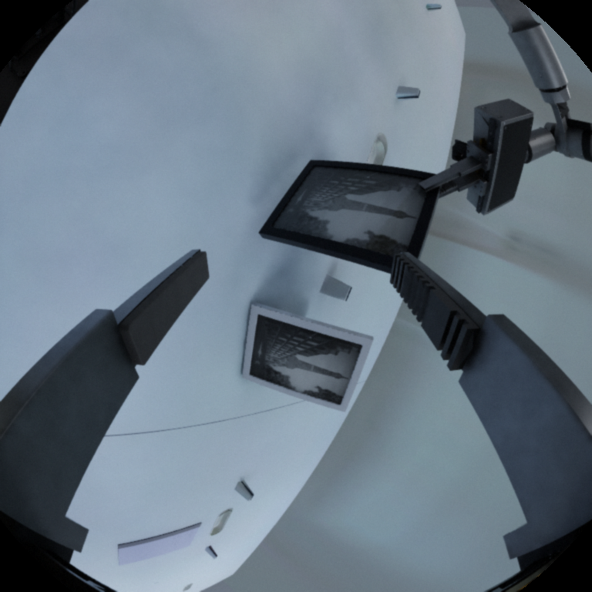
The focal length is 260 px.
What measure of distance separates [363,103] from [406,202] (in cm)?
34.2

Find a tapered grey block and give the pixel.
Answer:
(338, 290)

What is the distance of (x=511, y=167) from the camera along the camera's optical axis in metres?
0.223

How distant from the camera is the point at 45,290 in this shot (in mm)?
178

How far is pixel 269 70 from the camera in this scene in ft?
0.860

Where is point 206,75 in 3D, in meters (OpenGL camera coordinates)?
(-0.107, 0.265, -0.214)

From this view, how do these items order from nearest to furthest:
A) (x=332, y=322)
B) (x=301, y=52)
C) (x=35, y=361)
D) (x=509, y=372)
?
(x=509, y=372) → (x=35, y=361) → (x=301, y=52) → (x=332, y=322)

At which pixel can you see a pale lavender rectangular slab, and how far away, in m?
[172, 541], 0.479 m

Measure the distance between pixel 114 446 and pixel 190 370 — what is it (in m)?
0.197

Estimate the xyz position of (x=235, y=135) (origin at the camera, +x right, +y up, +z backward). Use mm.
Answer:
(-78, 208, -280)

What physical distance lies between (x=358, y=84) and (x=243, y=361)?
23.75 inches

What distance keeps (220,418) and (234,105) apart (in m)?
0.535

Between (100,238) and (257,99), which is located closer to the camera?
(100,238)

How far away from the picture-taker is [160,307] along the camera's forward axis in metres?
0.061

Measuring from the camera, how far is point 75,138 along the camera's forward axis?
0.492 feet

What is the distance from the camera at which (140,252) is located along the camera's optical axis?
0.254 metres

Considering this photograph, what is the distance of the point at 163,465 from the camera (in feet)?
1.248

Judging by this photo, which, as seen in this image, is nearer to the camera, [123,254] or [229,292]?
[123,254]

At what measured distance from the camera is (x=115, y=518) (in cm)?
30.9
